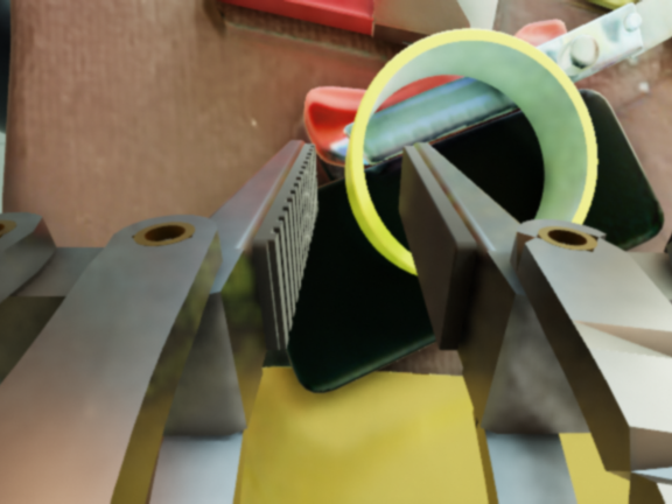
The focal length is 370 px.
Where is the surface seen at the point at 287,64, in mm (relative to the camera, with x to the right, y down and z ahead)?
(-20, -82, 163)

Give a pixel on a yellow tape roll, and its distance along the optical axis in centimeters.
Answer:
[446, 56], 12.3 centimeters

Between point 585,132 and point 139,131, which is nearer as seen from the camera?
point 585,132

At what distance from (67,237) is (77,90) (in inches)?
2.46

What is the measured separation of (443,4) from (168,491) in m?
0.181

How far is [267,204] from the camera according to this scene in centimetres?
6.3

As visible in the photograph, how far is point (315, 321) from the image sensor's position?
14.1cm

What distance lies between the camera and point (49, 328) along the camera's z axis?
0.028m

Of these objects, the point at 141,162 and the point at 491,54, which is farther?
the point at 141,162

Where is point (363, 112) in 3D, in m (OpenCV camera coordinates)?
(0.009, -0.043, 0.113)

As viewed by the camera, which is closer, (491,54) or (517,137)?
(491,54)

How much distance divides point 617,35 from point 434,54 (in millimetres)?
89

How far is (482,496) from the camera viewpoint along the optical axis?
0.147 m

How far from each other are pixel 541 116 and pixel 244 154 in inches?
4.72

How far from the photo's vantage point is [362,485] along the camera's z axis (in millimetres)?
149

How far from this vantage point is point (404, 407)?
0.492 ft

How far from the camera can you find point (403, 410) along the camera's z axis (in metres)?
0.150

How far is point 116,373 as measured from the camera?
2.4cm
